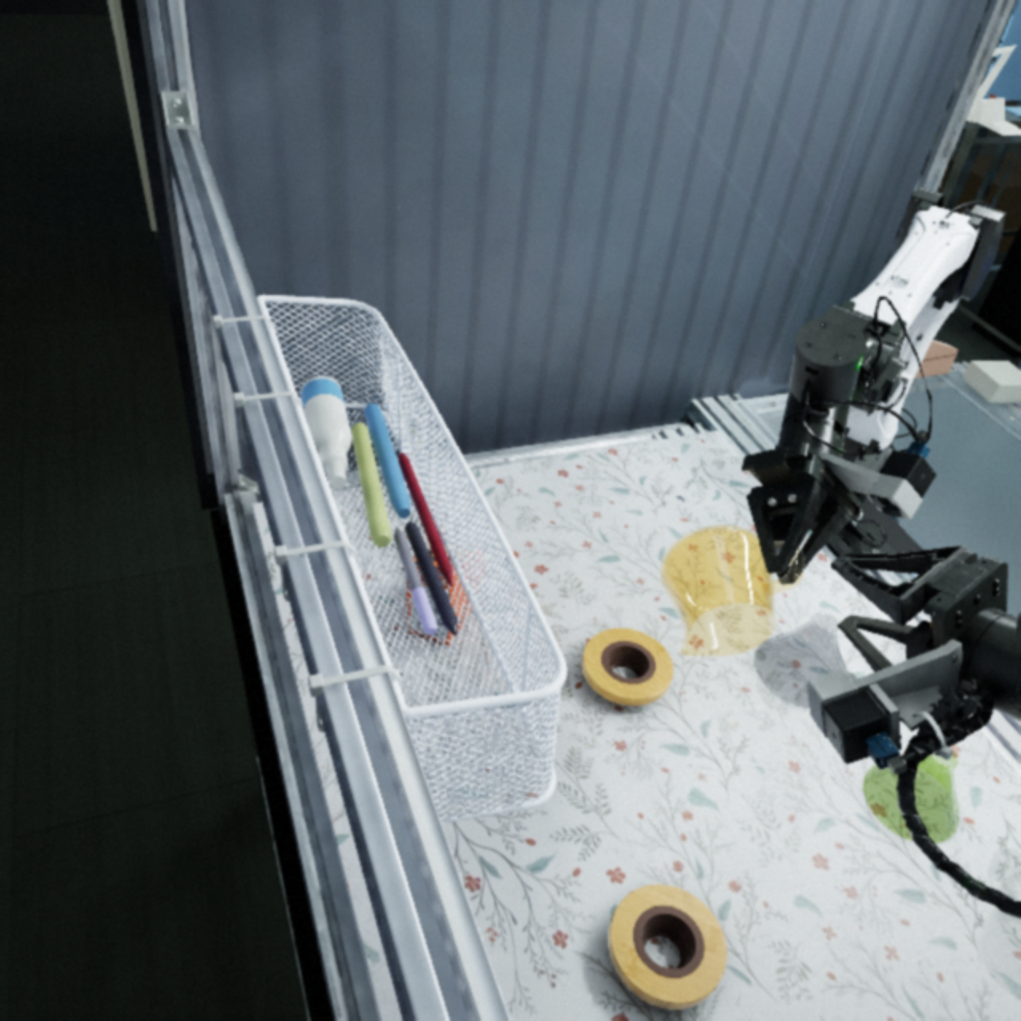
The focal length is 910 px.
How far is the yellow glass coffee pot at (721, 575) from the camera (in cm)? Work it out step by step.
Physical span: about 11.7 cm
Opposite edges: (731, 525), (731, 655)
Apparent span = 655 - 525 = 130 px
Depth = focal length * physical span / apparent span = 910 * 11.7 / 130 = 81.9 cm
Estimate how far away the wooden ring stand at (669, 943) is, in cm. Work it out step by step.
Physical span: about 9.9 cm
Opposite edges: (627, 987), (706, 907)
Apparent span = sqrt((706 - 627)^2 + (987 - 907)^2) = 112 px
Depth = focal length * physical span / apparent span = 910 * 9.9 / 112 = 80.4 cm
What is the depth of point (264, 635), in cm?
104.3
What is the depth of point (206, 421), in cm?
114.5
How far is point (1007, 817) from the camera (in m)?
0.926
